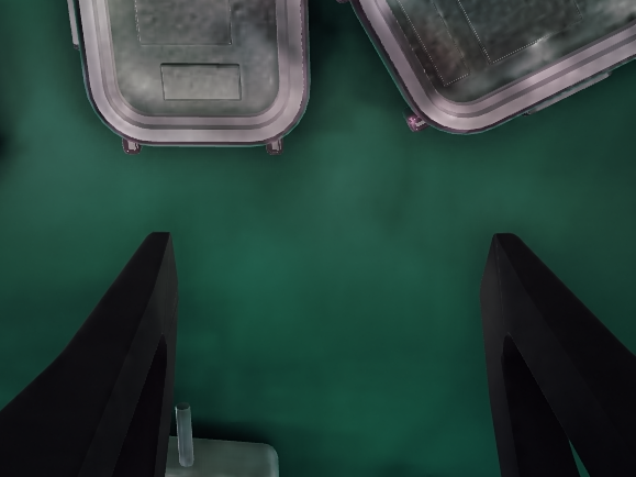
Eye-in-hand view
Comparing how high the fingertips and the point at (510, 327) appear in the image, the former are higher.
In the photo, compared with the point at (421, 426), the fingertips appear higher.
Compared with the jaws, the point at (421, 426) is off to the right.
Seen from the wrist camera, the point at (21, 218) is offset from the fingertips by 2.2in left.
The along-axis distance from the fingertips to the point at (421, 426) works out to 0.2in.
